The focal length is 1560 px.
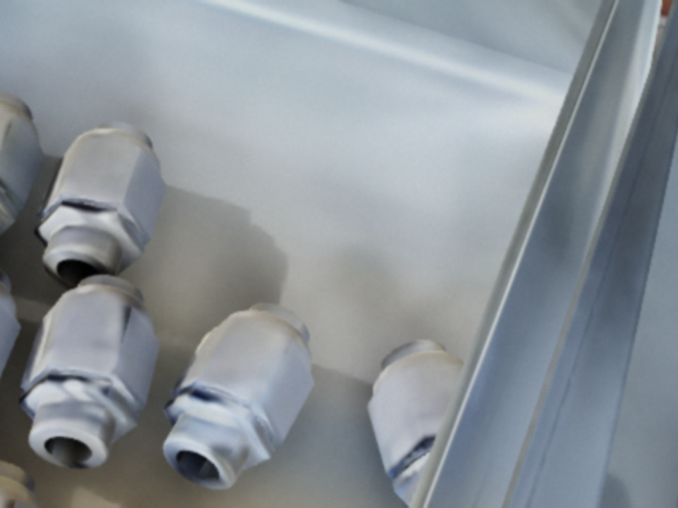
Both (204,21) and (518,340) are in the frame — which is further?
(204,21)

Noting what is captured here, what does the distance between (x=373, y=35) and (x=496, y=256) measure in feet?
0.28

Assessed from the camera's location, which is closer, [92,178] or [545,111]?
[92,178]

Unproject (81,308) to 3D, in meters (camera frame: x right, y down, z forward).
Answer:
(-0.059, 0.013, 0.360)

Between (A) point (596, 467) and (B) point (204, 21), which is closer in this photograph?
(A) point (596, 467)

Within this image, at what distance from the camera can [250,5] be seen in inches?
18.20

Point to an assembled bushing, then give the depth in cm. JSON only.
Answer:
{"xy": [111, 338], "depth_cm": 35.6}

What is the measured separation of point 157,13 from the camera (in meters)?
0.46

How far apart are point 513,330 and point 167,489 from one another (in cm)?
10.9

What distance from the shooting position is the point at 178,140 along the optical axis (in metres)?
0.43

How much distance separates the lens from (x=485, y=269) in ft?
1.36

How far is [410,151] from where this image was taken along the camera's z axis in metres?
0.43

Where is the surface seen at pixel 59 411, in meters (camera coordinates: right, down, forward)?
(-0.062, 0.035, 0.347)

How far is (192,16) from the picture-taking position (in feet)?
1.50

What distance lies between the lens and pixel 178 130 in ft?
1.41

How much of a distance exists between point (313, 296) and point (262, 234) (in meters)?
0.02

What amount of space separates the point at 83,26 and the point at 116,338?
128mm

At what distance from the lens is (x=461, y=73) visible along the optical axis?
45.6 centimetres
